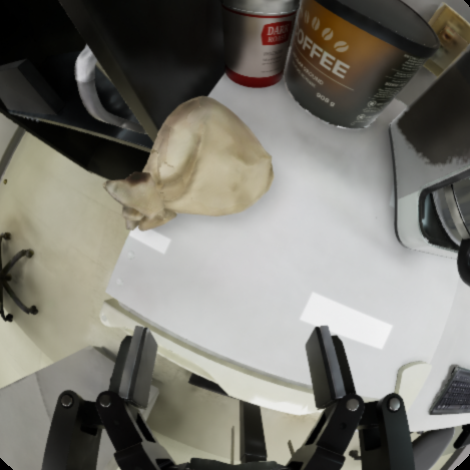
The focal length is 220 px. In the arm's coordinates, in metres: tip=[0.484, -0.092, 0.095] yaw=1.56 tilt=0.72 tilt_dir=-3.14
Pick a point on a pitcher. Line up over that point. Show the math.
Pitcher: pixel (87, 65)
Where the gripper would land: (233, 290)
Gap right in the image: about -0.156 m
Gap up in the image: about 0.230 m
Image right, in the arm's axes = (cos(yaw), sin(yaw)) = (cos(1.56), sin(1.56)) = (0.011, 1.000)
Image up, in the arm's axes = (-sin(yaw), cos(yaw)) = (-1.000, 0.011)
Move = gap right * image right + gap up * image up = -0.156 * (0.011, 1.000) + 0.230 * (-1.000, 0.011) = (-0.232, -0.153) m
Goal = tip + move = (0.484, -0.092) + (-0.232, -0.153) = (0.252, -0.245) m
Length of the move = sqrt((-0.232)^2 + (-0.153)^2) = 0.278 m
Already lined up (within 0.02 m)? 0.278 >= 0.02, so no
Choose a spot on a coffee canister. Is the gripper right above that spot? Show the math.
Coffee canister: pixel (372, 72)
Where the gripper would land: (233, 290)
Gap right in the image: about 0.139 m
Gap up in the image: about 0.208 m
Image right, in the arm's axes = (cos(yaw), sin(yaw)) = (cos(1.56), sin(1.56)) = (0.011, 1.000)
Image up, in the arm's axes = (-sin(yaw), cos(yaw)) = (-1.000, 0.011)
Move = gap right * image right + gap up * image up = 0.139 * (0.011, 1.000) + 0.208 * (-1.000, 0.011) = (-0.206, 0.141) m
Goal = tip + move = (0.484, -0.092) + (-0.206, 0.141) = (0.278, 0.049) m
Length of the move = sqrt((-0.206)^2 + 0.141^2) = 0.250 m
Lined up (within 0.02 m)? 0.250 >= 0.02, so no
